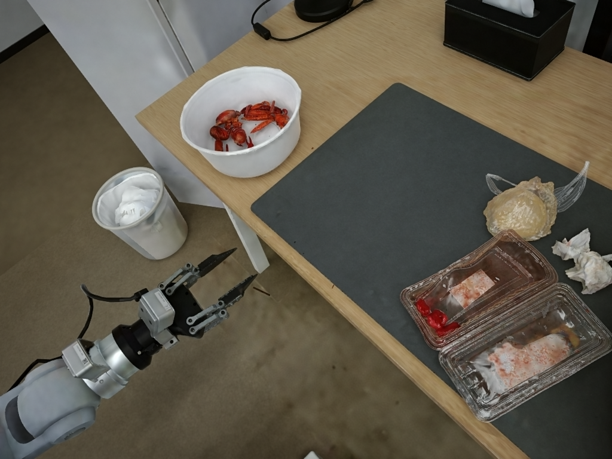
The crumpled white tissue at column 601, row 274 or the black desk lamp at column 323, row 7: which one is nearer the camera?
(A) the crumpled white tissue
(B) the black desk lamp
(A)
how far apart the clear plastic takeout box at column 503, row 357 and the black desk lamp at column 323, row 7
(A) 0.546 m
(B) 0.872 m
(B)
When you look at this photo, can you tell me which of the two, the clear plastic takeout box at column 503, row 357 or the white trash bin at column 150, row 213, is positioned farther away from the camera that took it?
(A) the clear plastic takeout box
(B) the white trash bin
(B)
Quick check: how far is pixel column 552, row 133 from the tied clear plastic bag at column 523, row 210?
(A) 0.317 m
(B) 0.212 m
(B)
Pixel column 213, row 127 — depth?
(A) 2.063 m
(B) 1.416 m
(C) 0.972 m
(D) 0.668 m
(C)
